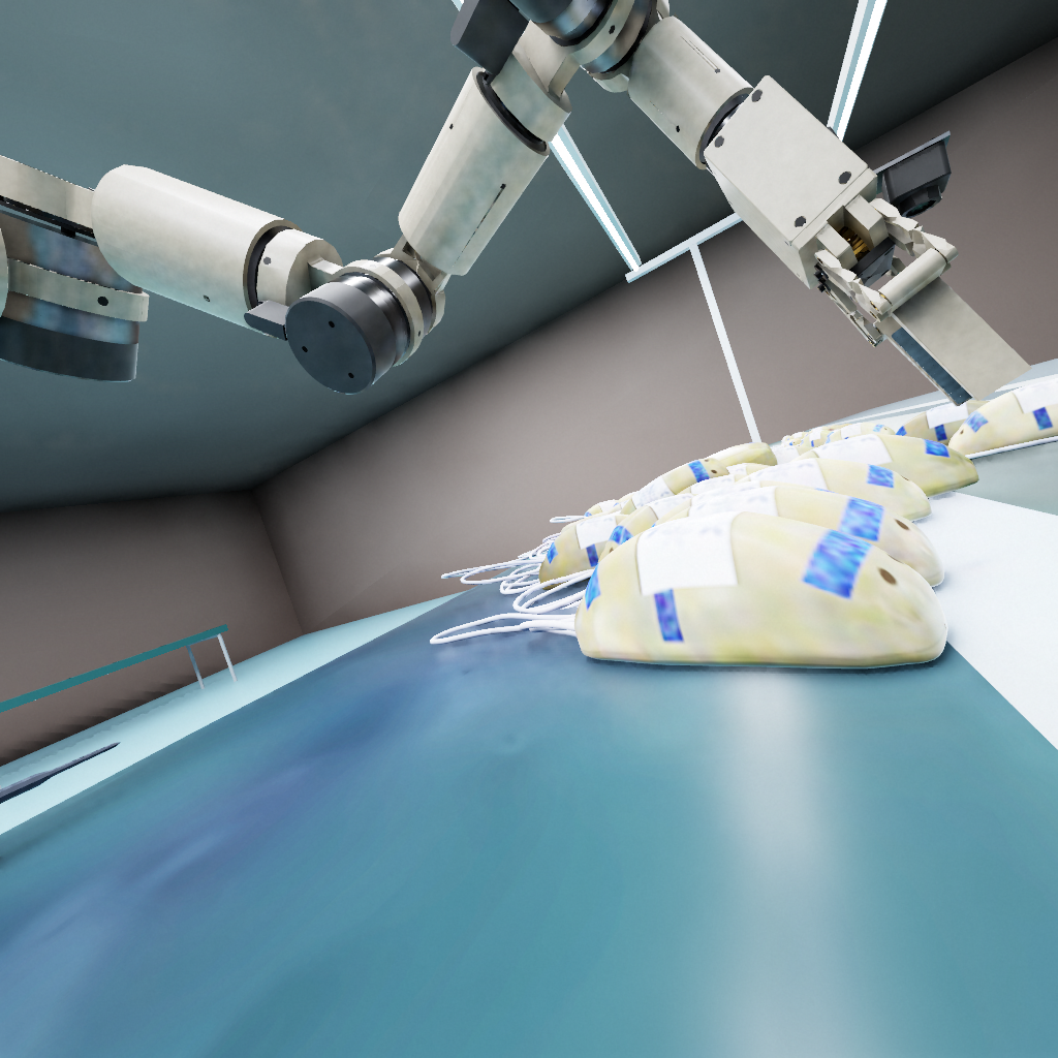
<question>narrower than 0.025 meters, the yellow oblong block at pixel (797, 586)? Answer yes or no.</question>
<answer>No.</answer>
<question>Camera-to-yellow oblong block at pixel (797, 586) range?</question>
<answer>Looks like 0.094 meters.</answer>
